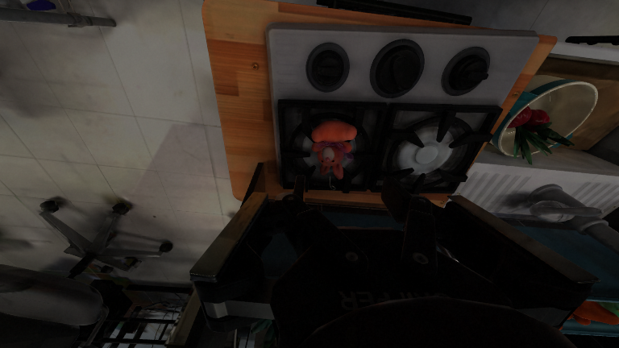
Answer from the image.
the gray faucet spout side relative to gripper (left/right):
Right.
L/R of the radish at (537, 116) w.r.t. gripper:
Right.
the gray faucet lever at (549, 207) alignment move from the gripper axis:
0.331 m to the right / 0.087 m down.
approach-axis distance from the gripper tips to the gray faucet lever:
0.094 m.
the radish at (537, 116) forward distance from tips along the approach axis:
0.178 m.
